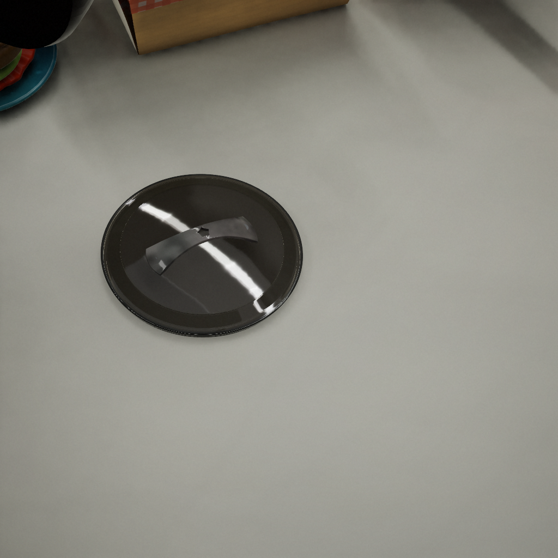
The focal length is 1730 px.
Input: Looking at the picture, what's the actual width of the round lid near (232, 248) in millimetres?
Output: I'd say 111 millimeters.
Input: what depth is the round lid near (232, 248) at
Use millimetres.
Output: Maybe 949 millimeters.
